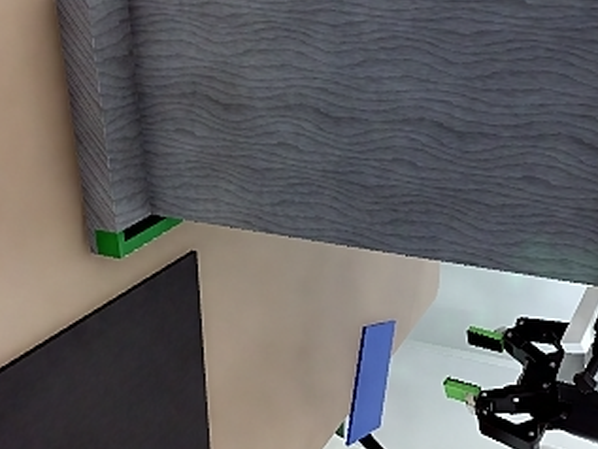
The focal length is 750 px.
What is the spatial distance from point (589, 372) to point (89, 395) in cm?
40.5

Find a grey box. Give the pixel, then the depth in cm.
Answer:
[410, 68], 34.8 cm

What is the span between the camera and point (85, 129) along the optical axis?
413 millimetres

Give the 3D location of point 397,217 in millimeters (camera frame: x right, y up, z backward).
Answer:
(50, 3, -380)

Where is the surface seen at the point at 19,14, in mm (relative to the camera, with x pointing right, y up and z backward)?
(-136, 103, -374)

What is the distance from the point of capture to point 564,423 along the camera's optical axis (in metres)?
0.680

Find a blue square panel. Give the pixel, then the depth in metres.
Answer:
[376,336], 0.918 metres

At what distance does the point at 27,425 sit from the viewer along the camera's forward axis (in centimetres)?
41.6

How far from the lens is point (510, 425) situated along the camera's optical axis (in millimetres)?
687

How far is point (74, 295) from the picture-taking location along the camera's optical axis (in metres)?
0.440

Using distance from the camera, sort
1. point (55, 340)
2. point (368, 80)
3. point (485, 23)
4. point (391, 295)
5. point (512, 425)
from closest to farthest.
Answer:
point (485, 23) < point (368, 80) < point (55, 340) < point (512, 425) < point (391, 295)

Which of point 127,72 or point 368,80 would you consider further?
point 127,72

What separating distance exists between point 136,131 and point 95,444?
0.626ft

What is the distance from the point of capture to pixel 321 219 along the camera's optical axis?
0.401 m

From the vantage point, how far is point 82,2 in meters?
0.384

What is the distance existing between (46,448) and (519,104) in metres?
0.313

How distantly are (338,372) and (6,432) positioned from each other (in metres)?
0.474

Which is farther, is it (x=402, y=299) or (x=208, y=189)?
(x=402, y=299)

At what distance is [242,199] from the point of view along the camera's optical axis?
0.419 meters
